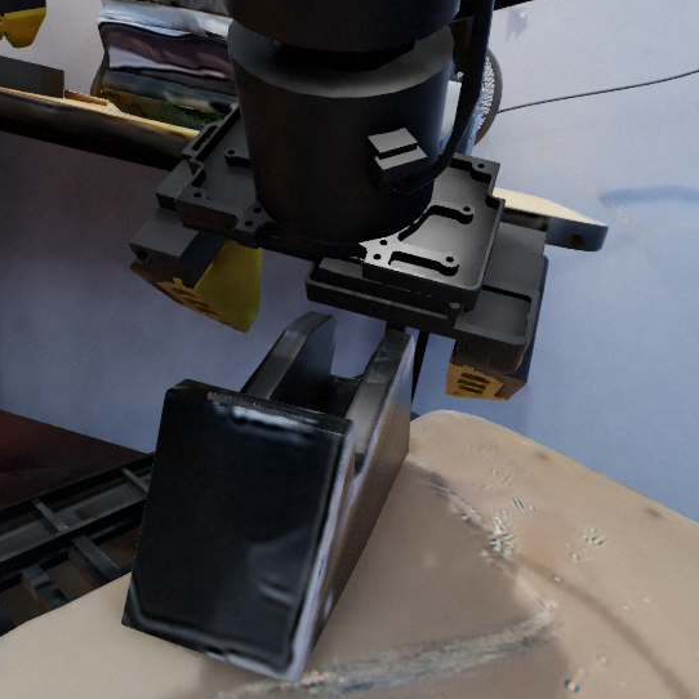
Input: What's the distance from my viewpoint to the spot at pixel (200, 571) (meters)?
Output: 0.168 m
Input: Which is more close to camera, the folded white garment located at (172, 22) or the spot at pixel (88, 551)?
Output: The spot at pixel (88, 551)
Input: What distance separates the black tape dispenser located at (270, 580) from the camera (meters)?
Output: 0.162 m
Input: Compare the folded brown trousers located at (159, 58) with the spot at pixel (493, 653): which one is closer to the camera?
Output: The spot at pixel (493, 653)
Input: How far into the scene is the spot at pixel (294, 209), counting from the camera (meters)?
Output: 0.151 m
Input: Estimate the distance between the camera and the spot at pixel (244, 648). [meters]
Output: 0.166 m
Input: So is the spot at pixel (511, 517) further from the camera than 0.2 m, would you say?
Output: Yes
